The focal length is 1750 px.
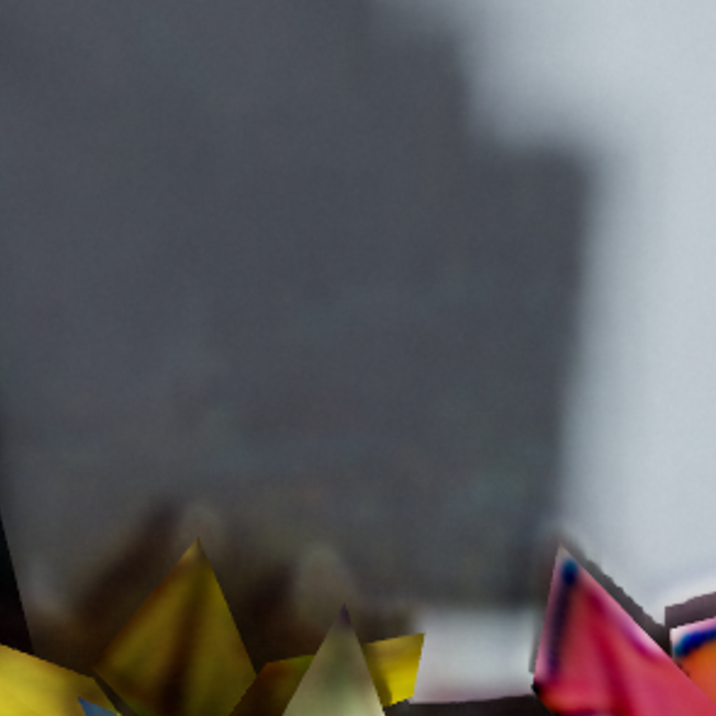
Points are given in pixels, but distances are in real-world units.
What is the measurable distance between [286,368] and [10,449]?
0.133 ft

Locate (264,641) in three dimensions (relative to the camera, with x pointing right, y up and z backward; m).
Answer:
(-0.014, -0.042, -0.260)

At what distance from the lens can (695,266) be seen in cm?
23.2

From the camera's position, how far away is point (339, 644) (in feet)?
0.780

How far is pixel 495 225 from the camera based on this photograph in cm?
22.8

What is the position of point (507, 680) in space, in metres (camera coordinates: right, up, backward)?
(0.023, -0.049, -0.266)

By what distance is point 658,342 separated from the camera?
238mm

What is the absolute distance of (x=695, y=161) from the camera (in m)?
0.225

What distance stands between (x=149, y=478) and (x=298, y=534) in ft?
0.076

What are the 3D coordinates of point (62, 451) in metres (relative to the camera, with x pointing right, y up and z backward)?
(-0.041, -0.013, -0.242)

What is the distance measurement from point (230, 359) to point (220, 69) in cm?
4.1

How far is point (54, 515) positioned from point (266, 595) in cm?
3.4

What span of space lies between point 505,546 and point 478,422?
2.2cm

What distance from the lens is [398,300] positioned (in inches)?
9.16

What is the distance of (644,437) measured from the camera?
9.66 inches

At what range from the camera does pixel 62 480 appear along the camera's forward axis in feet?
0.802

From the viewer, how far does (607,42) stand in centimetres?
21.6
